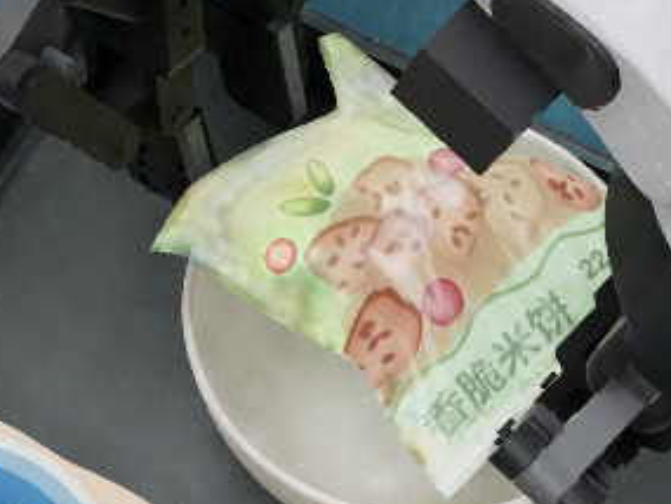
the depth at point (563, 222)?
89.5 cm
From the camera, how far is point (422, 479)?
95.2 cm
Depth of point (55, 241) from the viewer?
99.1 cm
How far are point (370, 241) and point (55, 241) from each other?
13.5 cm
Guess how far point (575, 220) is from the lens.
89.7 cm
